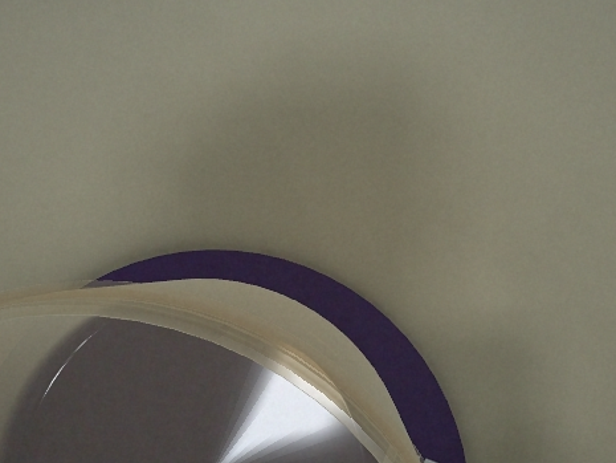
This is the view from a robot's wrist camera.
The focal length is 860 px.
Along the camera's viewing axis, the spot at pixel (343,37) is 0.205 m out.
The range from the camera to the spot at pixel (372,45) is 0.205 m.
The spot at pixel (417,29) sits 0.205 m from the camera.
